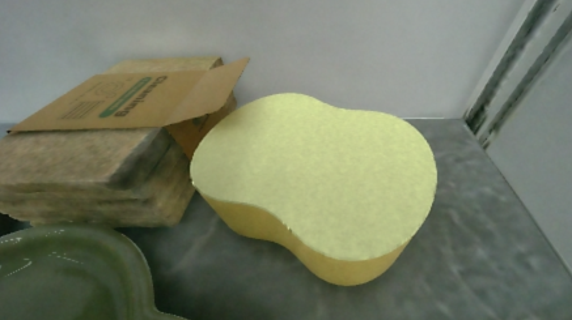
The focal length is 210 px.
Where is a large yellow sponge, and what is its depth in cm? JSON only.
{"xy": [380, 192], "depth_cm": 9.8}
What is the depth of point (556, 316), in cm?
10.1
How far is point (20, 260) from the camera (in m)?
0.12
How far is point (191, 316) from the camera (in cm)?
10.8
